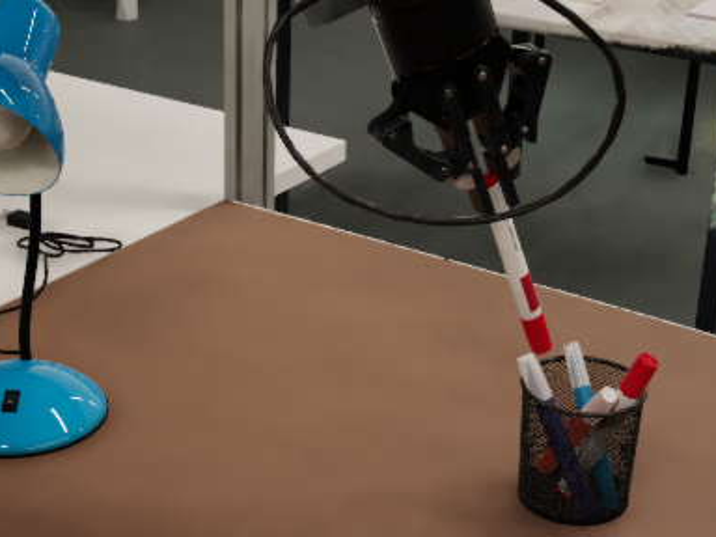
How far does point (148, 489) lie from the point of view of this shot in cm?
116
What distance separates the black mesh pen holder at pixel (547, 506) from the camera in cm?
114
Compare the depth of point (468, 329) and point (429, 480). Which is farther?
point (468, 329)
Give me the depth of point (159, 181). [cm]
178
How much distance separates the camera from point (554, 327) in cm?
144
How far apart are the black mesh pen holder at pixel (547, 506) and point (554, 327) in real space, point to point in cm?
33
What is the distance between the camera and point (349, 377) in cm?
134
